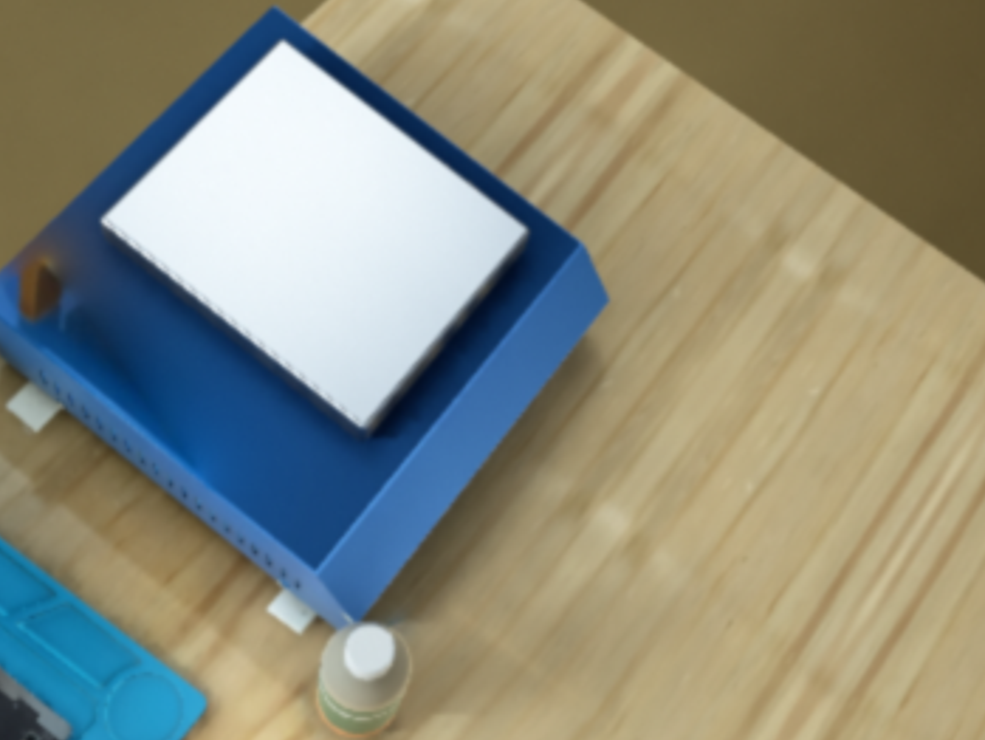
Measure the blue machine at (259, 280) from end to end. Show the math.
Real span ≈ 26.6 cm
Edge pixels: (111, 164), (486, 457)
Span in the image = √((486 - 111)² + (457 - 164)²) = 476 px
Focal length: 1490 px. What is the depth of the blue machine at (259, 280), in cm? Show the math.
Distance = focal length × real span / span in the image = 1490 × 26.6 / 476 = 83.3 cm
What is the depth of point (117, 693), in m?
0.816
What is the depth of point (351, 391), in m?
0.788
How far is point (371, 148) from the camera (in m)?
0.844
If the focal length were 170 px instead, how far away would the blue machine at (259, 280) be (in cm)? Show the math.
Distance = focal length × real span / span in the image = 170 × 26.6 / 476 = 9.5 cm
